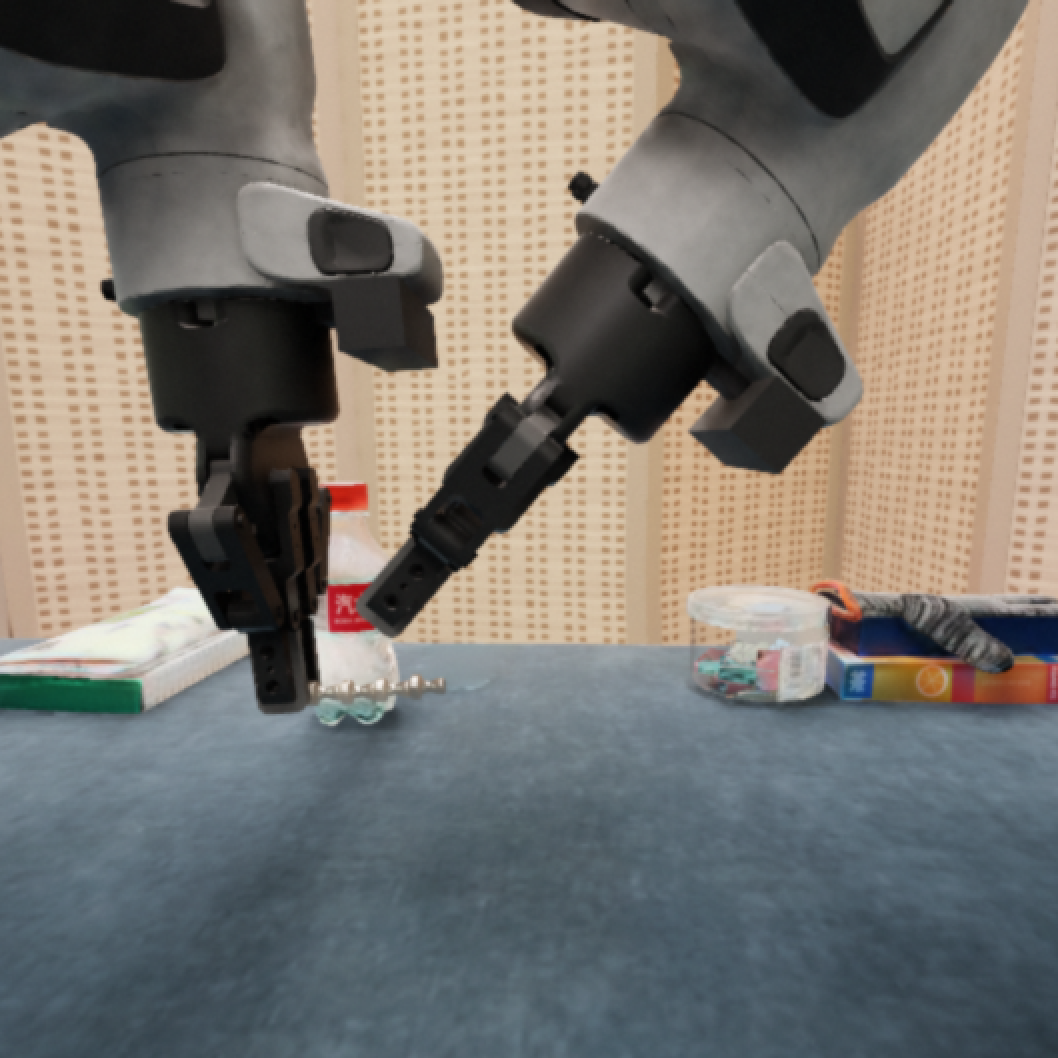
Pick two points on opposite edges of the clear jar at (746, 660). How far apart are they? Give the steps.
Real size ≈ 9.5 cm
Edges: (690, 658), (825, 664)
Size in pixels = √((825 − 690)² + (664 − 658)²) = 135 px
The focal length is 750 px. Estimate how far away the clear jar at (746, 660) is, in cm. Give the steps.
Depth = focal length × real size ÷ size in pixels = 750 × 9.5 ÷ 135 = 52.8 cm
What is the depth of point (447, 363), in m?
1.227
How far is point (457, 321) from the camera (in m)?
1.212
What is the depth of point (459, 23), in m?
1.131
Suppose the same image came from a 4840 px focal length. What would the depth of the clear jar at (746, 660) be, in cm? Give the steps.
Depth = focal length × real size ÷ size in pixels = 4840 × 9.5 ÷ 135 = 340.6 cm
